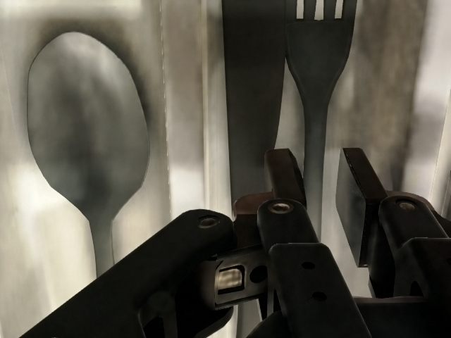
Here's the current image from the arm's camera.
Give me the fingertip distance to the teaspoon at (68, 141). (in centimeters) The teaspoon at (68, 141) is 8.0 cm away.
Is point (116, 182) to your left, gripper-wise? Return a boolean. True
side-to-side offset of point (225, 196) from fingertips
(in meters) My estimate is 0.027 m left.
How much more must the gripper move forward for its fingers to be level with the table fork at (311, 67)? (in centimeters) It's 0.9 cm.
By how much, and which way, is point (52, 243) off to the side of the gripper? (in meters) Something like 0.090 m left.
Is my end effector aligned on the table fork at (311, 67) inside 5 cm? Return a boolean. True
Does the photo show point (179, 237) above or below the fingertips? Point (179, 237) appears below the fingertips in the photo.
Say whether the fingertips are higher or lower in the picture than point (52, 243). In the picture, the fingertips appear higher than point (52, 243).
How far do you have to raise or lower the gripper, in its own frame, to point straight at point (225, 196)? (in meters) Go 0.012 m down.
